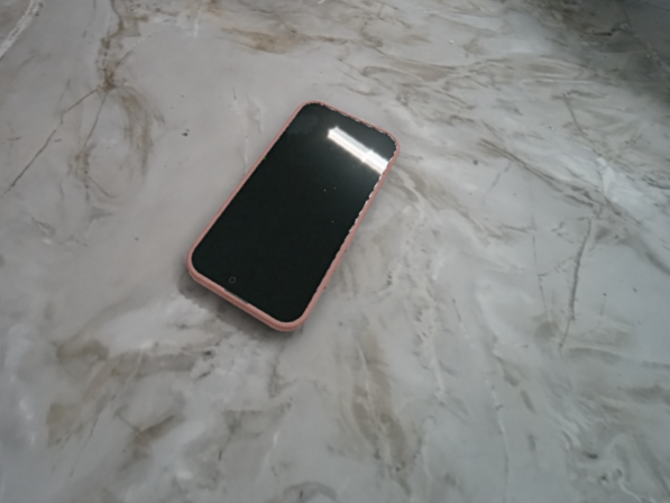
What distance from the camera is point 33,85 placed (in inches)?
9.94

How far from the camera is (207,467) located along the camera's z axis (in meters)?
0.190

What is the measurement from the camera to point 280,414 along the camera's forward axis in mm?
205

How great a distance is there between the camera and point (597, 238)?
11.03 inches

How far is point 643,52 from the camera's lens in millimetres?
363

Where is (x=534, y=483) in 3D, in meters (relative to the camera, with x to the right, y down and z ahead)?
(0.088, 0.105, 0.217)

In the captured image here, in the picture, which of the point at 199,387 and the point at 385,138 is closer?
the point at 199,387

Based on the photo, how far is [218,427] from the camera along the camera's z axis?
0.646ft

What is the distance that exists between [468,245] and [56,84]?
0.302 metres

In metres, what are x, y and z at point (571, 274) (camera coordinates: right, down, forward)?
(0.132, 0.011, 0.266)

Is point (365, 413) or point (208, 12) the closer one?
point (365, 413)

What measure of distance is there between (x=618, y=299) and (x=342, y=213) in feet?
0.531

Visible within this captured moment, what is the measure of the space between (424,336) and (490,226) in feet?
0.280

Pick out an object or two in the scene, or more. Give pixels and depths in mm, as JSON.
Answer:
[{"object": "phone", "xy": [290, 225], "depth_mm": 234}]

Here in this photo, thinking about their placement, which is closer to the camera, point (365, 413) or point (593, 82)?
point (365, 413)

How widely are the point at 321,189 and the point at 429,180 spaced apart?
2.94 inches

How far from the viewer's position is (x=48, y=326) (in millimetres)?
198

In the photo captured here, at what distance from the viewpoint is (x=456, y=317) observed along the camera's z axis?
0.242 m
